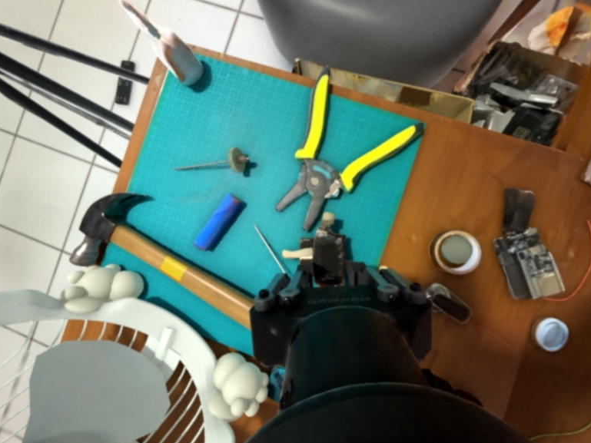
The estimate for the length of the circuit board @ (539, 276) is 63 mm.
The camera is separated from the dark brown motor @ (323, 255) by 223 mm.
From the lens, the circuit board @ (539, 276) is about 217 mm away.
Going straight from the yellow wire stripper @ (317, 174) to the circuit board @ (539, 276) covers 238 mm.
